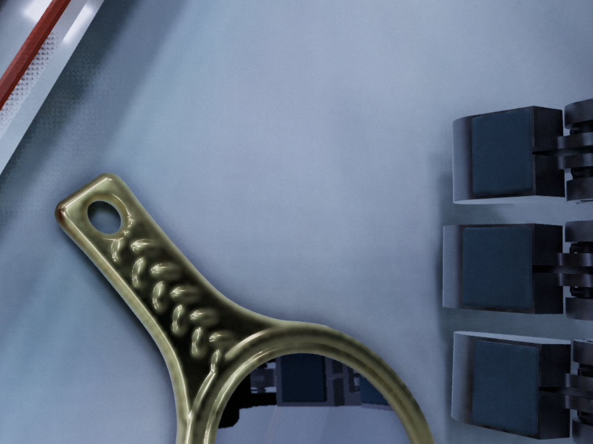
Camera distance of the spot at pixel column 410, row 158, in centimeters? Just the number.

16.7

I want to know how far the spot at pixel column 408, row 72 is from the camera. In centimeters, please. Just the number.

17.4

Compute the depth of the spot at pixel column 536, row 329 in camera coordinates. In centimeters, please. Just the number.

18.2

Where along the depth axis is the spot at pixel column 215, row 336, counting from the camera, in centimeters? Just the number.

11.6

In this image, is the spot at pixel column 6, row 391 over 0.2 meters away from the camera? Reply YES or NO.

NO.

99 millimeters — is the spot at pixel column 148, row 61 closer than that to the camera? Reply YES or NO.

NO.

